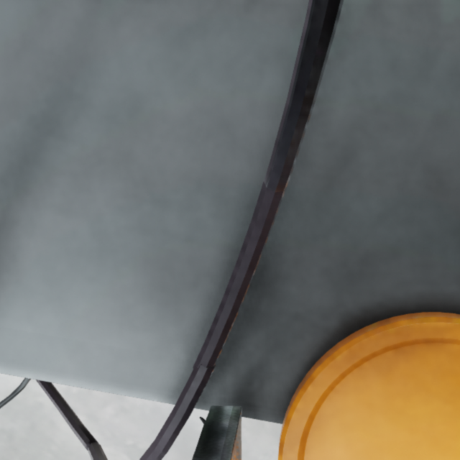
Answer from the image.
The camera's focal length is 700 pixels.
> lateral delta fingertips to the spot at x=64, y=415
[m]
It's 0.113 metres to the left.
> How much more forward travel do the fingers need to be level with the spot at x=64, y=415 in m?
0.075 metres in the pointing direction.
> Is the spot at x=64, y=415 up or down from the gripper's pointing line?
Go down.
